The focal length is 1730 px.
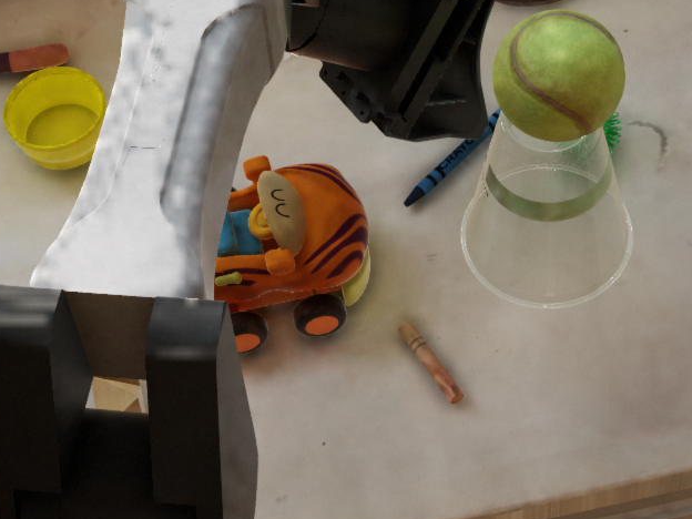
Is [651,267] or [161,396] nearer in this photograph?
[161,396]

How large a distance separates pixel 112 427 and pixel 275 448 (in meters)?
0.256

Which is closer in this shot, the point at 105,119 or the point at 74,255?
the point at 74,255

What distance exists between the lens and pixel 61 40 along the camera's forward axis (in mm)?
1066

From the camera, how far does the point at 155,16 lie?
0.708m

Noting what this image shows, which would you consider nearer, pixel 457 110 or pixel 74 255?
pixel 74 255

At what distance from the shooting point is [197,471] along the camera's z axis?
62.6 centimetres

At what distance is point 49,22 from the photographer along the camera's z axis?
1075 millimetres

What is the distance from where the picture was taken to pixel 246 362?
93.6cm

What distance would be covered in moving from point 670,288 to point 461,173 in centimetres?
13.7

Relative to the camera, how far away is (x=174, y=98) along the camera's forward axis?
679mm

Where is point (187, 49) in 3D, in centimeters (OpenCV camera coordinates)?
(-6.4, -8.5, 69.5)

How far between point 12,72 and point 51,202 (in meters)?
0.103

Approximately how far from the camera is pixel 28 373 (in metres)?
0.619

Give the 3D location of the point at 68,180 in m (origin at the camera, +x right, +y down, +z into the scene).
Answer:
(-0.162, -0.046, 1.010)

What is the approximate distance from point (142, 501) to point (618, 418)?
337mm

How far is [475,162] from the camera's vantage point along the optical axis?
0.993 metres
